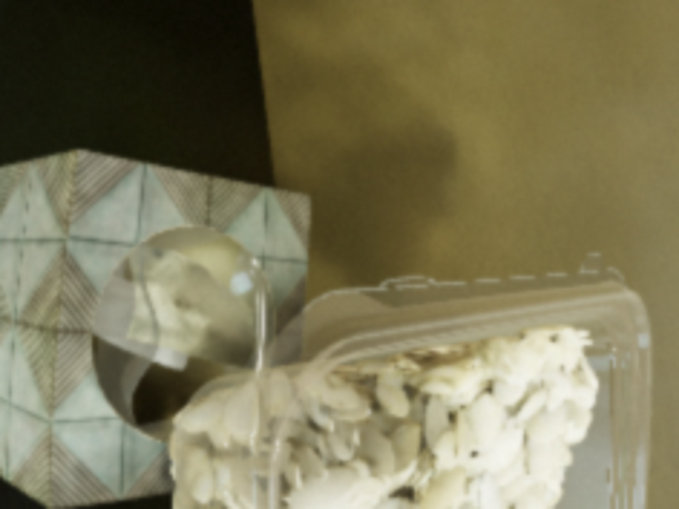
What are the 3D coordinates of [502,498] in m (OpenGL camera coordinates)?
(0.055, -0.081, -0.219)

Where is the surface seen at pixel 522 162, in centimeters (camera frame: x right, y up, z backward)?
(9.4, 4.5, -35.1)

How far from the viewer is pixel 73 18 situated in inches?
12.99

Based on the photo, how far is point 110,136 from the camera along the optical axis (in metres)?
0.352

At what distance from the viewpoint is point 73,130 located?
0.333 metres

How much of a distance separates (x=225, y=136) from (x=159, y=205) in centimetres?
20.6

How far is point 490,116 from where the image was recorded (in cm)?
35.6

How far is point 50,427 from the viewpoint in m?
0.191

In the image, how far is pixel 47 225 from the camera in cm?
20.3

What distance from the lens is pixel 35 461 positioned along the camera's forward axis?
195 millimetres

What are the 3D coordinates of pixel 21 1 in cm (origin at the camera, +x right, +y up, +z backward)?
(-15.6, 12.4, -30.5)

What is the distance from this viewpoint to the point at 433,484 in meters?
0.210

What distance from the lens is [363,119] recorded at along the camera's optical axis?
40.4 cm
